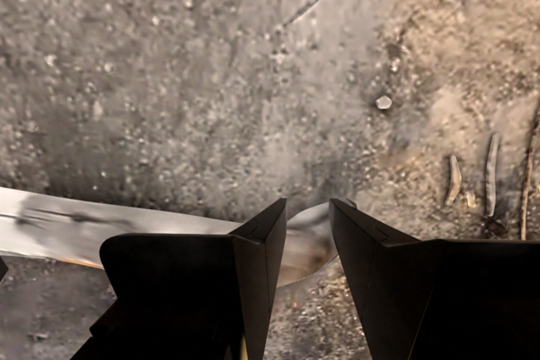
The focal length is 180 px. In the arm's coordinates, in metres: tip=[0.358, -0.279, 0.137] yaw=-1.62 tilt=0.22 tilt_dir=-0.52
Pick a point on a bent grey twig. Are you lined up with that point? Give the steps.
Bent grey twig: pixel (491, 186)
Where the gripper would land: (295, 185)
Gap right in the picture ≈ 0.191 m
Gap up in the picture ≈ -0.005 m
Picture right, in the arm's axes = (cos(yaw), sin(yaw)) = (cos(-1.62), sin(-1.62)) = (-0.049, -0.999)
Picture up, in the arm's axes = (-sin(yaw), cos(yaw)) = (0.999, -0.049)
Move = gap right × picture right + gap up × picture up = 0.191 × (-0.049, -0.999) + (-0.005) × (0.999, -0.049) = (-0.014, -0.191) m
Target = tip + move = (0.358, -0.279) + (-0.014, -0.191) = (0.344, -0.470) m
Length of the move = √((-0.014)² + (-0.191)²) = 0.192 m
Lined up (within 0.02 m)? 0.192 ≥ 0.02, so no
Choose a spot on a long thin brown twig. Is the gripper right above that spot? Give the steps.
Long thin brown twig: pixel (526, 183)
Where the gripper would land: (295, 185)
Gap right in the picture ≈ 0.231 m
Gap up in the picture ≈ -0.002 m
Picture right, in the arm's axes = (cos(yaw), sin(yaw)) = (cos(-1.62), sin(-1.62)) = (-0.049, -0.999)
Picture up, in the arm's axes = (-sin(yaw), cos(yaw)) = (0.999, -0.049)
Move = gap right × picture right + gap up × picture up = 0.231 × (-0.049, -0.999) + (-0.002) × (0.999, -0.049) = (-0.013, -0.231) m
Target = tip + move = (0.358, -0.279) + (-0.013, -0.231) = (0.345, -0.510) m
Length of the move = √((-0.013)² + (-0.231)²) = 0.231 m
Lined up (within 0.02 m)? 0.231 ≥ 0.02, so no
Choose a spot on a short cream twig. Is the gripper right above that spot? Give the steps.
Short cream twig: pixel (453, 162)
Where the gripper would land: (295, 185)
Gap right in the picture ≈ 0.151 m
Gap up in the picture ≈ 0.019 m
Picture right, in the arm's axes = (cos(yaw), sin(yaw)) = (cos(-1.62), sin(-1.62)) = (-0.049, -0.999)
Picture up, in the arm's axes = (-sin(yaw), cos(yaw)) = (0.999, -0.049)
Move = gap right × picture right + gap up × picture up = 0.151 × (-0.049, -0.999) + 0.019 × (0.999, -0.049) = (0.012, -0.152) m
Target = tip + move = (0.358, -0.279) + (0.012, -0.152) = (0.370, -0.431) m
Length of the move = √(0.012² + (-0.152)²) = 0.152 m
Lined up (within 0.02 m)? 0.152 ≥ 0.02, so no
